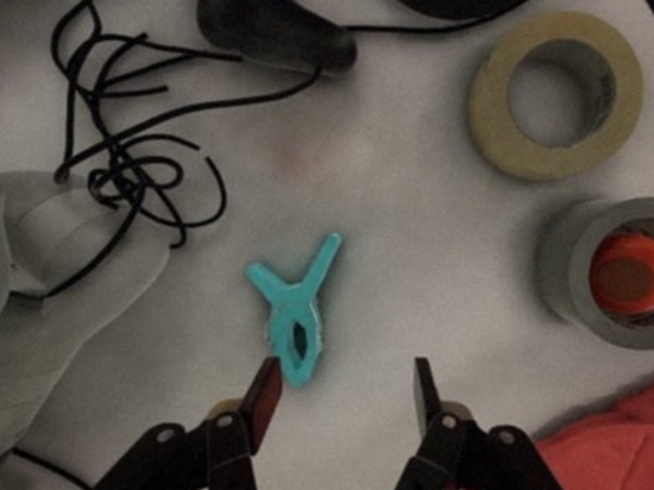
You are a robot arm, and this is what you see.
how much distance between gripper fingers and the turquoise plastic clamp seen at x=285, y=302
About 93 mm.
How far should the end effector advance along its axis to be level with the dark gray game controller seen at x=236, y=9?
72 mm from the fingertips.
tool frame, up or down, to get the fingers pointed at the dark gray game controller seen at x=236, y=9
It's up in the gripper's frame.
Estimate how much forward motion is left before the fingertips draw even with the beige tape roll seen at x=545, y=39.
96 mm more.
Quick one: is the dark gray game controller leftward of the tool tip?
Yes.
